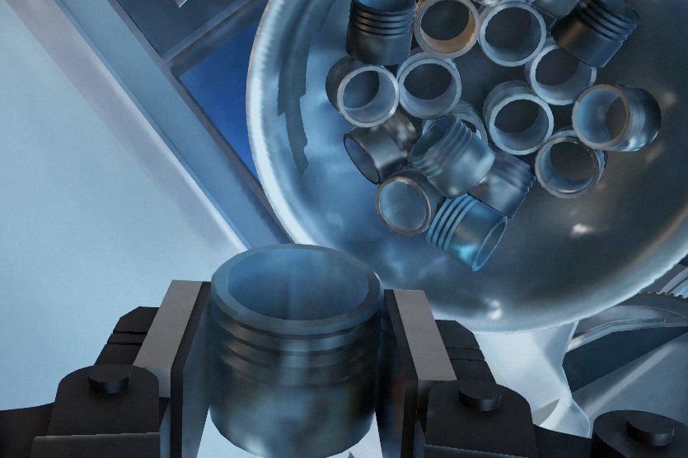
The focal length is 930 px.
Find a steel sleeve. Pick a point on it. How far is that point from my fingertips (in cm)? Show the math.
Where the fingertips would meet: pixel (294, 355), depth ≈ 15.1 cm
Steel sleeve: pixel (314, 326), depth ≈ 13.9 cm
Forward = object depth - fingertip depth = 13.9 - 15.1 = -1.2 cm
Right of the fingertips ≈ 0.3 cm
Down from the fingertips ≈ -0.7 cm
Straight-line distance = √(forward² + right² + down²) = √((-1.2)² + 0.3² + (-0.7)²) = 1.4 cm
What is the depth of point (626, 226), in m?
0.403
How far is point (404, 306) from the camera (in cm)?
14.4
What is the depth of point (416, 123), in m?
0.442
